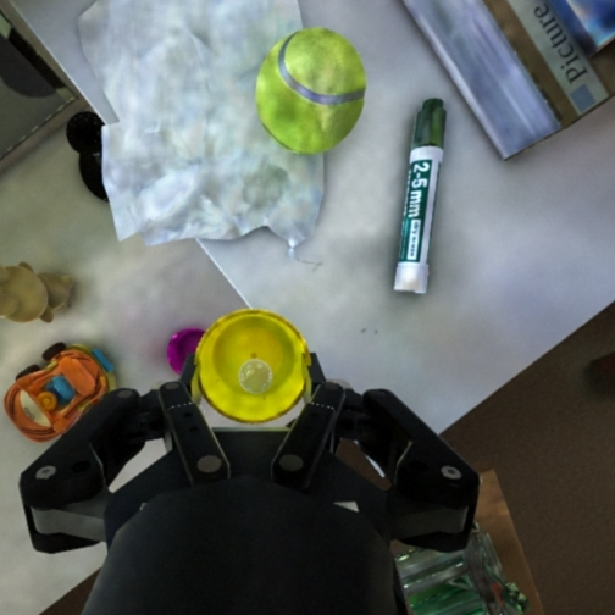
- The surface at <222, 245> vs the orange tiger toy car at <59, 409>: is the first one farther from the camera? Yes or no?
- no
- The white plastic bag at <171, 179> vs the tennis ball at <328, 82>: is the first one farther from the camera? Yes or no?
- yes
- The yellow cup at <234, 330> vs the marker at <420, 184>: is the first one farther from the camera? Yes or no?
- no
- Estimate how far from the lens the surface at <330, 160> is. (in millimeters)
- about 267 mm
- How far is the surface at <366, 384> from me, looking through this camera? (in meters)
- about 0.276 m
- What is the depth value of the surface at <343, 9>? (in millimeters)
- about 266 mm
